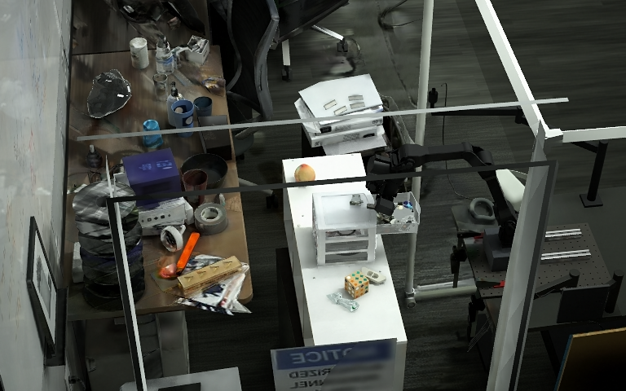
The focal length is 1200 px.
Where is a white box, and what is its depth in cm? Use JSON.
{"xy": [178, 212], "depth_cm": 418.1}
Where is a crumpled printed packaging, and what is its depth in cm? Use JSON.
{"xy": [209, 299], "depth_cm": 402.6}
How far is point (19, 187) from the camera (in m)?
3.405
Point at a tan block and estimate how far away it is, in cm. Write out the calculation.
Position in the image: (211, 272)
Edges: (178, 287), (240, 262)
Apparent size = √((240 − 178)² + (287 − 262)²) = 67 px
Physical size ≈ 22.5 cm
Depth = focal length × physical size / apparent size = 1200 × 22.5 / 67 = 403.0 cm
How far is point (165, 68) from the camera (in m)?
4.910
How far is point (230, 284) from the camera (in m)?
4.074
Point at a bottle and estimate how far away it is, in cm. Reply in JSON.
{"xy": [167, 59], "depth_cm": 488.1}
